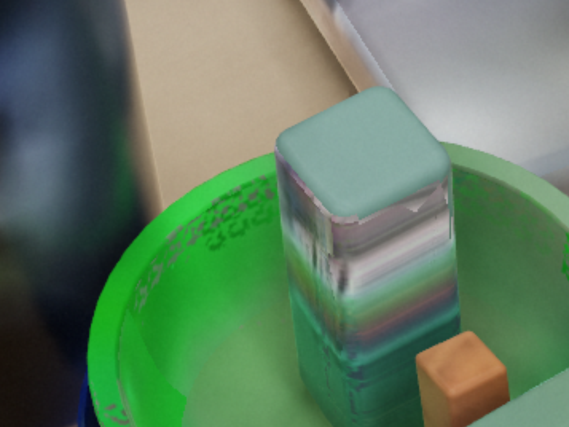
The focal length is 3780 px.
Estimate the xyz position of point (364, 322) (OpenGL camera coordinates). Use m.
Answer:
(0.020, -0.028, -0.971)

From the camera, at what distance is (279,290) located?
3.388 ft

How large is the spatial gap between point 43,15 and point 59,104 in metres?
0.031

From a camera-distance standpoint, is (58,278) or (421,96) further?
(421,96)

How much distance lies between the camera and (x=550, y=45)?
1.077 m

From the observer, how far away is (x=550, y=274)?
100.9cm

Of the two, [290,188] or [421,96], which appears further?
[421,96]

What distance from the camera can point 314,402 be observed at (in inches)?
40.28

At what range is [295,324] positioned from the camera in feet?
3.294

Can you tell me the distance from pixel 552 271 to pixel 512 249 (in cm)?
1.5

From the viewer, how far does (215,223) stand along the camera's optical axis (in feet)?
3.329

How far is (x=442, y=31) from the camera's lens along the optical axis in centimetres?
108.6

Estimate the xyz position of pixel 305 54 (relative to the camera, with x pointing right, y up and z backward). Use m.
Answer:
(0.006, 0.048, -1.134)

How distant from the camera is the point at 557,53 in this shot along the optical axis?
1075 mm

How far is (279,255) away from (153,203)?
0.038m

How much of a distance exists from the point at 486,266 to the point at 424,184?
83 millimetres

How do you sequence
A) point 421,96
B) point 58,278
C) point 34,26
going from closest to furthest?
point 34,26, point 58,278, point 421,96
